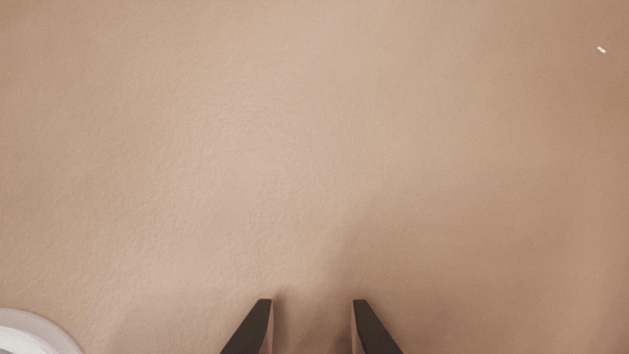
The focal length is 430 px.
Prompt: Please say whether the spot at (x=620, y=297) lies to the right of the robot's hand.
Response: yes

Prompt: Which way is the spot at (x=521, y=156) from the fingertips, left or right, and how far? Round it.
Response: right by 3 inches

Prompt: In this picture, how far from the camera is the spot at (x=620, y=297)? Round it.
Response: 6 inches

Prompt: Is the spot at (x=356, y=143) positioned less than 4.7 inches from the arm's fingertips?
Response: yes

